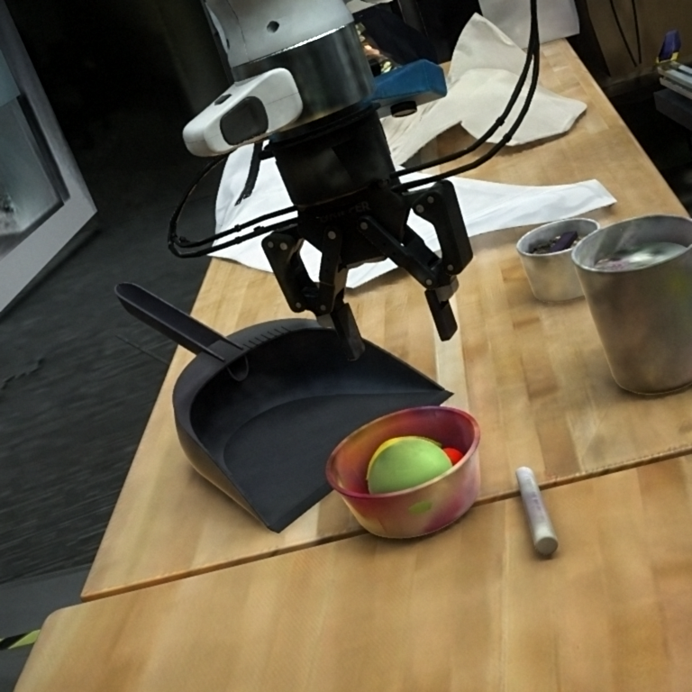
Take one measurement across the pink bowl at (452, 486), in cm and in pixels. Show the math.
Physical size ≈ 10.5 cm
Edges: (341, 496), (478, 450)
Size in the image = sqrt((478 - 341)^2 + (496 - 450)^2) = 145 px
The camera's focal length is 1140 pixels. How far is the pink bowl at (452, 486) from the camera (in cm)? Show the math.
Depth = focal length * physical size / size in the image = 1140 * 10.5 / 145 = 82.6 cm
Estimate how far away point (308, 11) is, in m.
0.703
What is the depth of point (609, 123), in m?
1.562
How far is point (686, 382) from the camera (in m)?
0.900
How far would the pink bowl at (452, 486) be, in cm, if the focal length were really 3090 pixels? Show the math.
Depth = focal length * physical size / size in the image = 3090 * 10.5 / 145 = 223.8 cm
